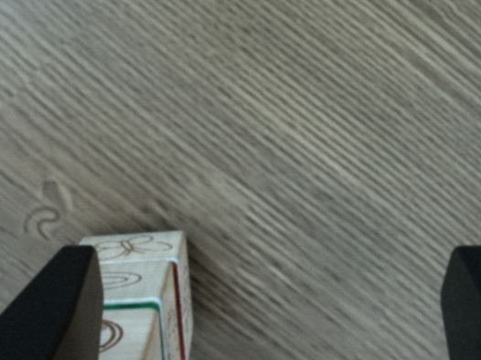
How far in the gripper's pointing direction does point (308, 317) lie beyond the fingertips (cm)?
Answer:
7.5 centimeters
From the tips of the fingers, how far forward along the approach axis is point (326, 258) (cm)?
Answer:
8.3 centimeters
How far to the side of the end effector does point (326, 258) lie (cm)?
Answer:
Right: 2.3 centimeters
